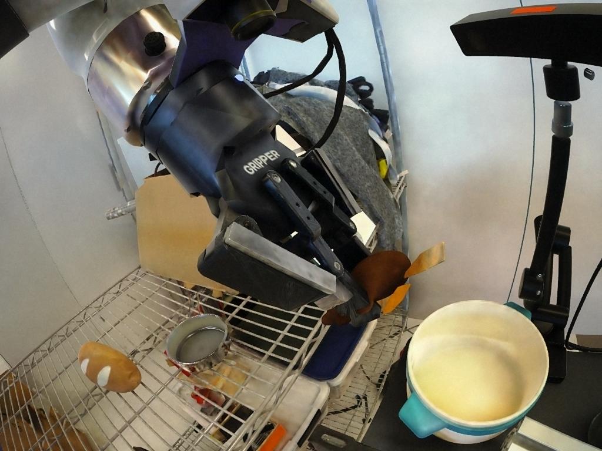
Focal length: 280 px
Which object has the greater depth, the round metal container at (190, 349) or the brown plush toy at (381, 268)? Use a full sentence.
Of the round metal container at (190, 349) and the brown plush toy at (381, 268), the more remote from the camera is the round metal container.
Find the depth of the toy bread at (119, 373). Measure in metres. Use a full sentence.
The toy bread at (119, 373) has a depth from the camera of 0.286 m.
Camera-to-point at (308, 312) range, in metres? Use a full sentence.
The distance from the camera to the point at (308, 312) is 0.937 m.
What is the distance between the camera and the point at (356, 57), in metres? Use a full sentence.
The distance between the camera and the point at (356, 57) comes out to 0.781 m.
